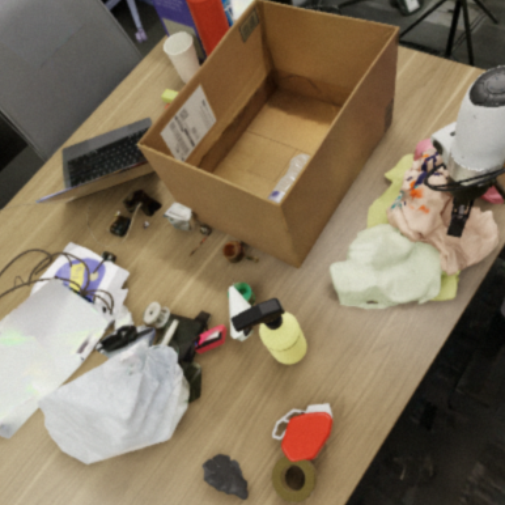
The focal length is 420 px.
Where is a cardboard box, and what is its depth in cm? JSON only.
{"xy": [267, 89], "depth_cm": 116.7}
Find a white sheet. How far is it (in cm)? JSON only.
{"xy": [11, 391], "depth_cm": 96.5}
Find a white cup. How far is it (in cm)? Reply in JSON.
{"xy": [181, 41], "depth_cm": 125.4}
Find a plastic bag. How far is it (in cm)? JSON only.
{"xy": [94, 410], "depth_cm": 72.4}
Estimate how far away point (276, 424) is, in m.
0.83
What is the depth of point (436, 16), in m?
2.12
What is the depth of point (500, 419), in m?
1.32
